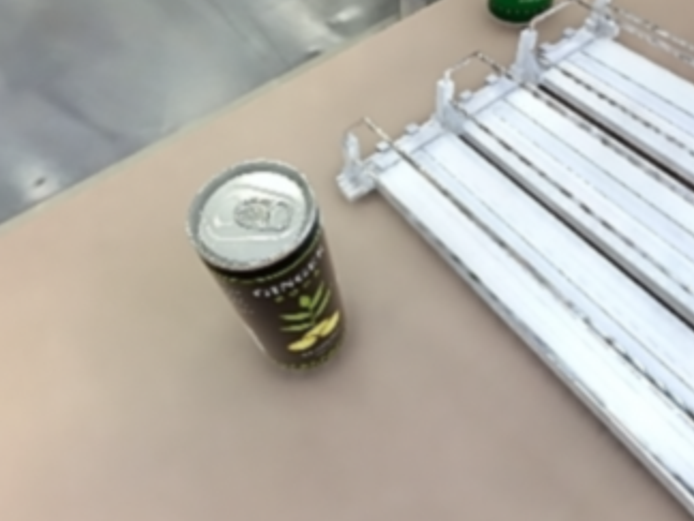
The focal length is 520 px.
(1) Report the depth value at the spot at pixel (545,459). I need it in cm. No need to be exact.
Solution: The spot at pixel (545,459) sits about 26 centimetres away.
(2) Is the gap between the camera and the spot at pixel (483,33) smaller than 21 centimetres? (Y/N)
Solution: N
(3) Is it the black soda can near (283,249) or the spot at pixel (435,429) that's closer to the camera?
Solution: The black soda can near (283,249), by the look of it.
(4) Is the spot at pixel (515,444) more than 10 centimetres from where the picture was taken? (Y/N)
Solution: Y
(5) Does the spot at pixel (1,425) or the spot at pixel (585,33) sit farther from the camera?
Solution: The spot at pixel (585,33).
